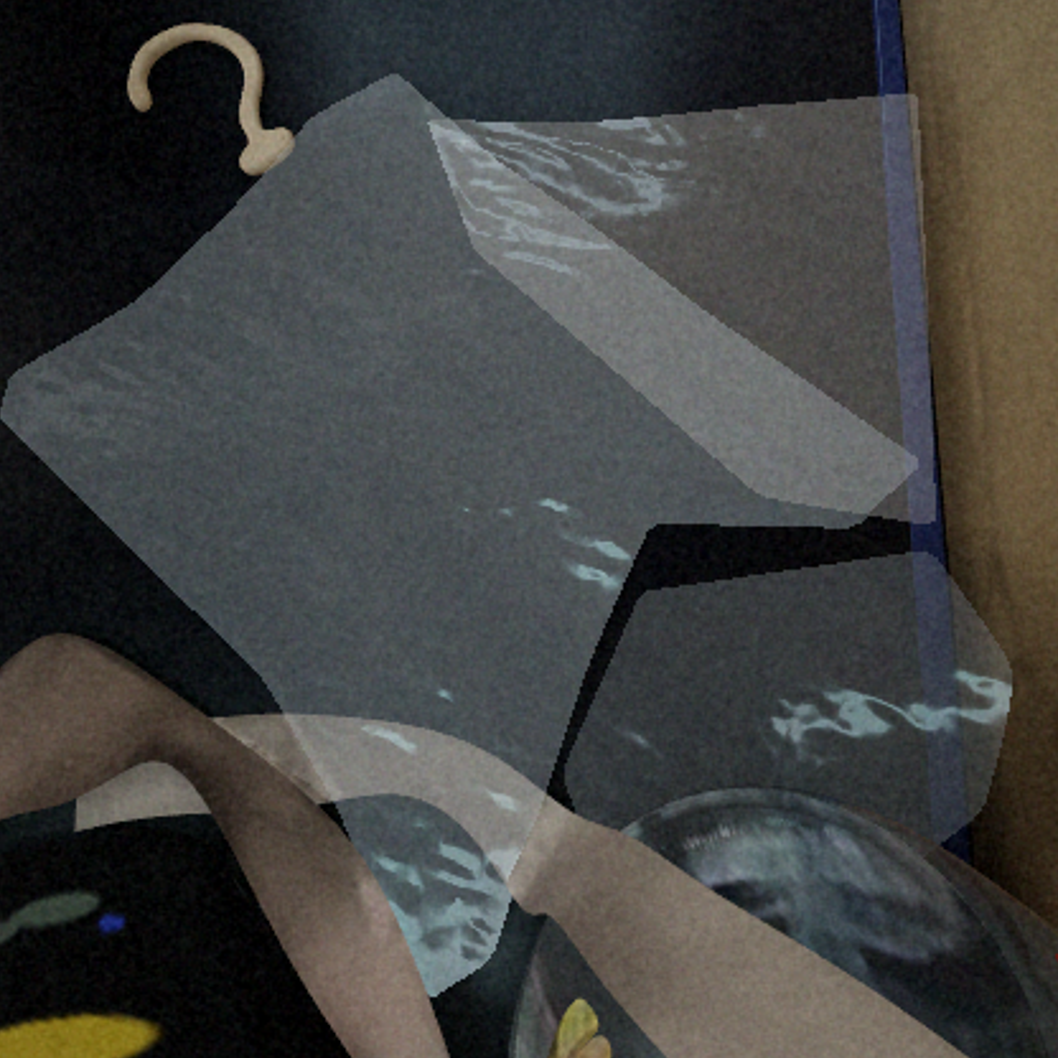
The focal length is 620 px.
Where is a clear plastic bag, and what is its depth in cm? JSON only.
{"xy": [621, 311], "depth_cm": 18.3}
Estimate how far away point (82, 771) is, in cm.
16.7
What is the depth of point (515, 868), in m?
0.155
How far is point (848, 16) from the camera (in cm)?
24.2
